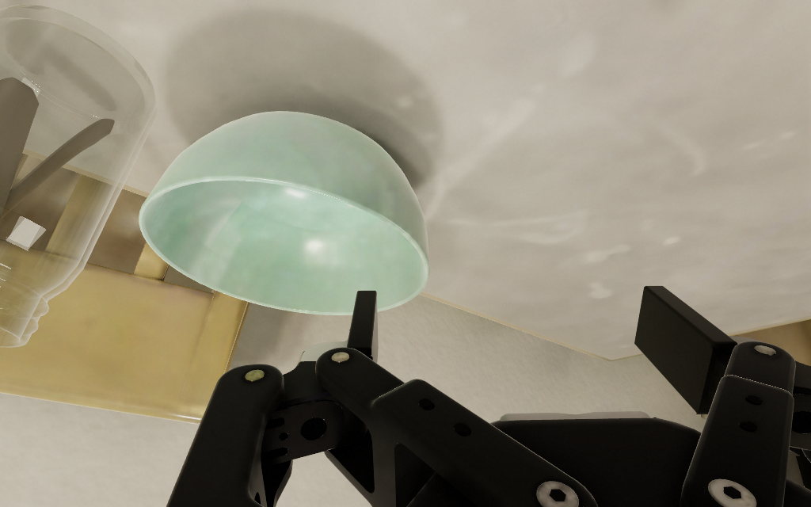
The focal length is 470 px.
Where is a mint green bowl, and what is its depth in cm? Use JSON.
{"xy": [253, 188], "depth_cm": 29.7}
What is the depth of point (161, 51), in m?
0.230
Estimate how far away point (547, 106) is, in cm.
23.4
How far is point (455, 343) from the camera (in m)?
0.721
